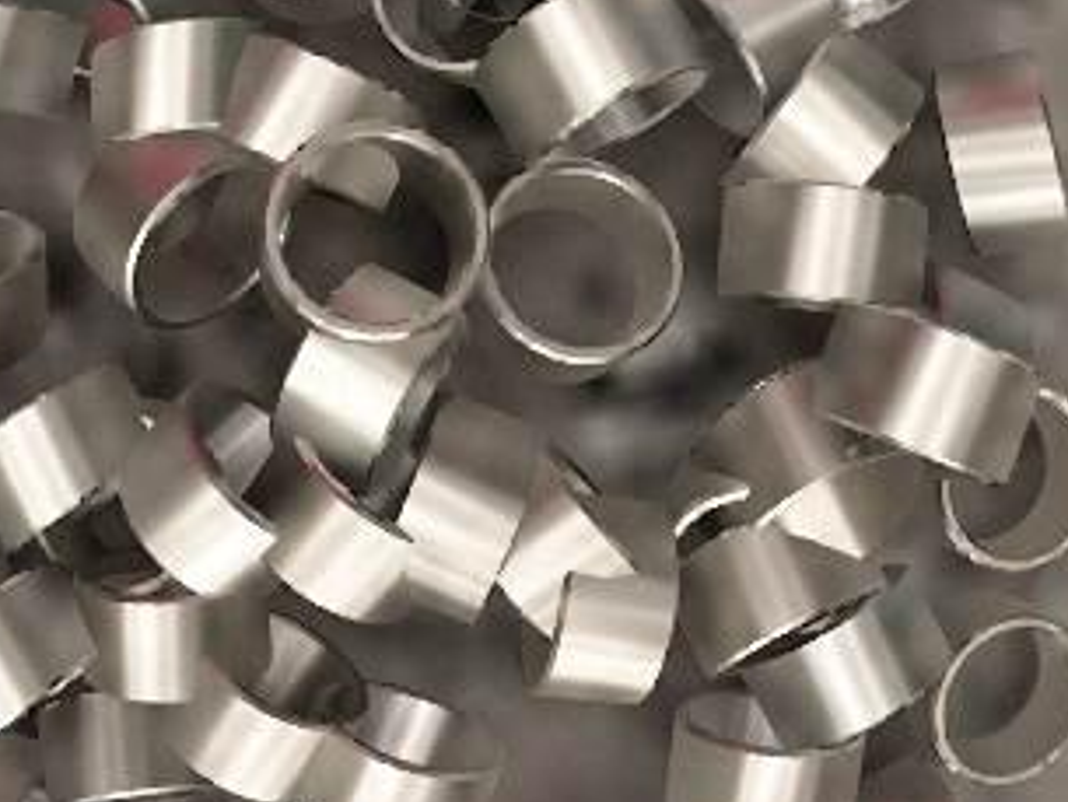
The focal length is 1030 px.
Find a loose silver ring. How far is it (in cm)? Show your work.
Position in the image: (449, 194)
Opposite edges: (259, 232), (490, 232)
Size in pixels = 490 - 259 = 231 px
Actual size ~ 1.7 cm
Distance = focal length * actual size / size in pixels = 1030 * 1.7 / 231 = 7.6 cm
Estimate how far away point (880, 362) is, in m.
0.071
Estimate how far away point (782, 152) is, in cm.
7.5
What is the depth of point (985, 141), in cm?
7.3
